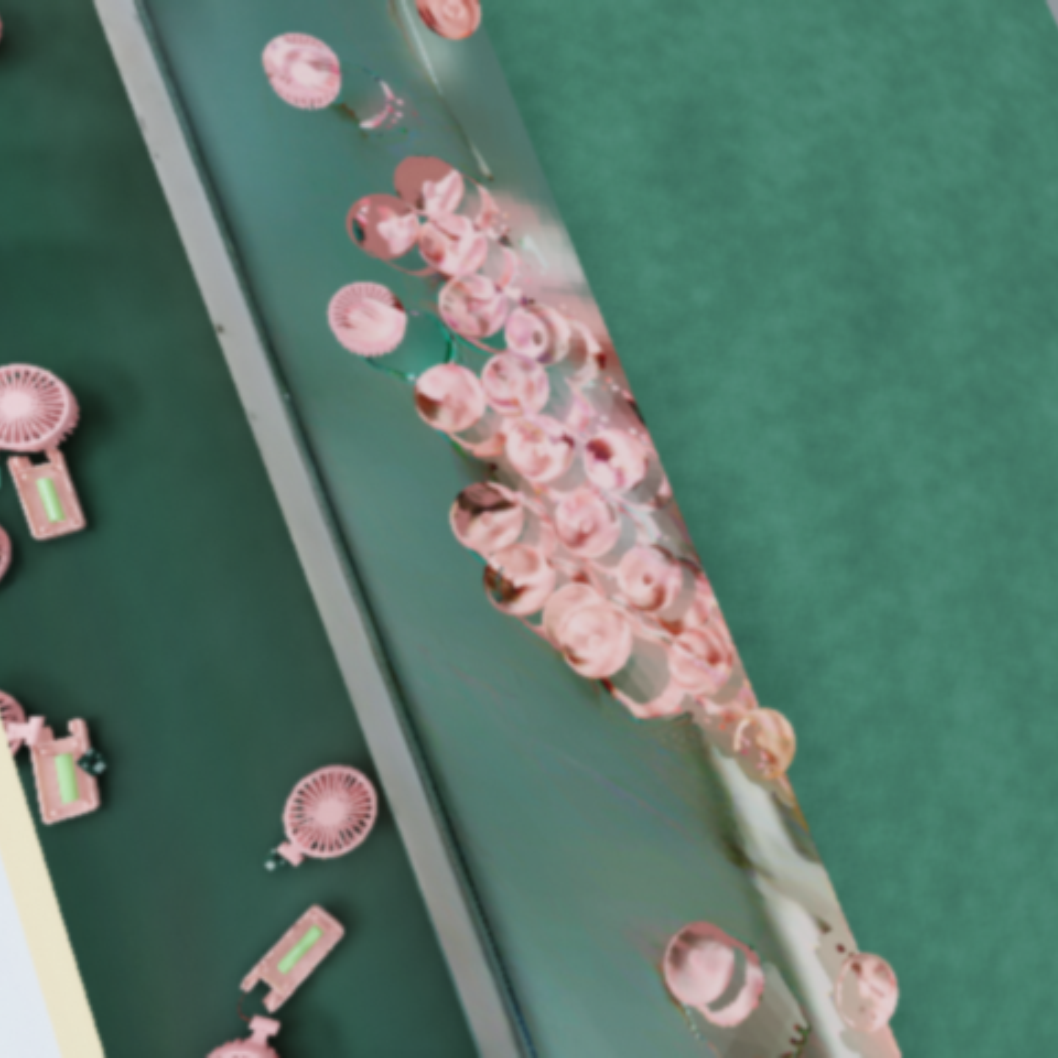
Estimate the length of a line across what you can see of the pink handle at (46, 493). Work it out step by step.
Physical size ≈ 8.3 cm
Edges: (37, 465), (60, 535)
Apparent size = √((60 − 37)² + (535 − 465)²) = 74 px
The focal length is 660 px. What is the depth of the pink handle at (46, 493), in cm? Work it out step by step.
Distance = focal length × physical size / apparent size = 660 × 8.3 / 74 = 74.0 cm
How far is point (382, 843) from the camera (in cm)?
76.0
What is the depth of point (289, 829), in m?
0.700
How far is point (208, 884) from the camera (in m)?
0.708
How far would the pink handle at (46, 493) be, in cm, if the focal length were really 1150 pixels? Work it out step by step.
Distance = focal length × physical size / apparent size = 1150 × 8.3 / 74 = 129.0 cm
